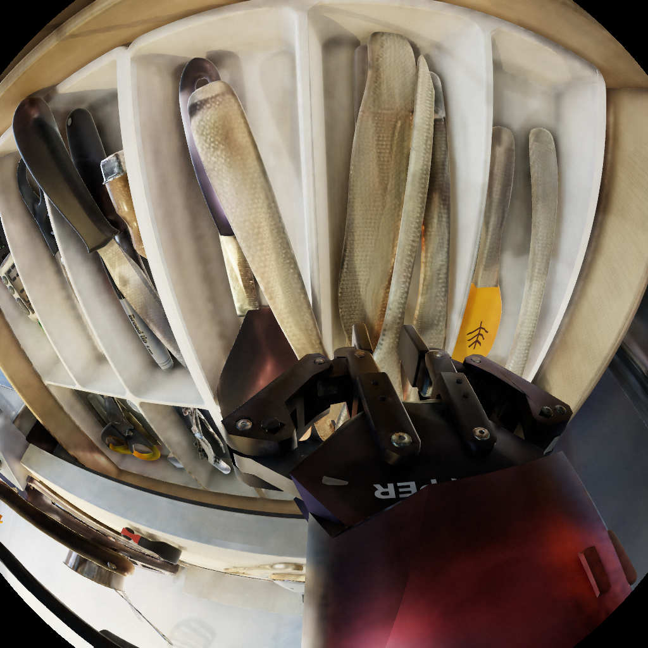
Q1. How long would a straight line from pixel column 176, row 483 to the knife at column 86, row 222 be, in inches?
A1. 15.8

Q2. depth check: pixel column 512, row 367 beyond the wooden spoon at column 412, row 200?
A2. Yes.

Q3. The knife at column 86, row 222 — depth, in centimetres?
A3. 13.3

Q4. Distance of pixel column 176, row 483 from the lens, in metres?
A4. 0.357

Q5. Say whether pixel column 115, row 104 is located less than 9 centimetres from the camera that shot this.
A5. No.

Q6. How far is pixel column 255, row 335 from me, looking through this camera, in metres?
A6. 0.215

